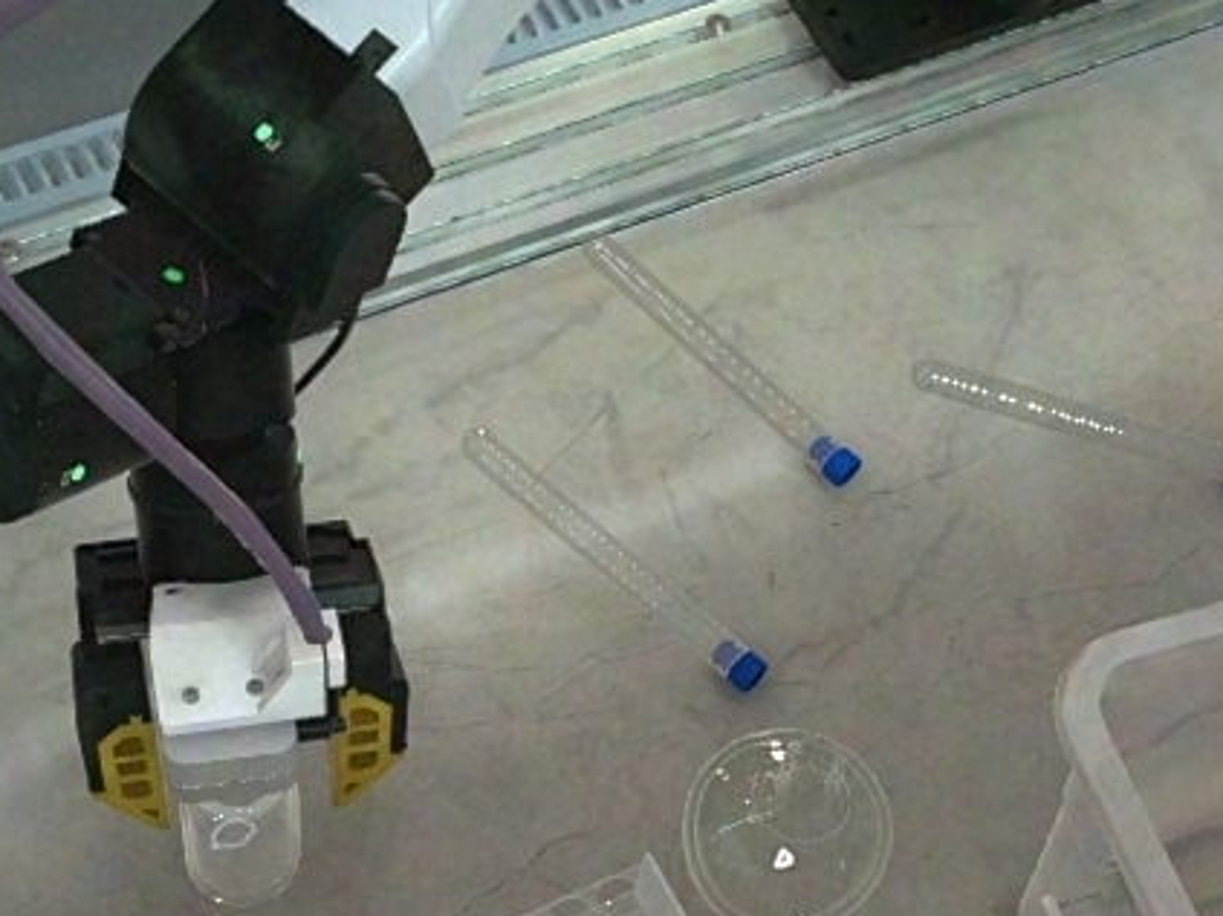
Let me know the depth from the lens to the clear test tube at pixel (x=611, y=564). Approx. 97cm
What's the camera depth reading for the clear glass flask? Approx. 86cm
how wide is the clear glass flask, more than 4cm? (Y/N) Y
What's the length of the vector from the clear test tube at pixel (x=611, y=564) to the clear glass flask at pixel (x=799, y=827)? Approx. 16cm
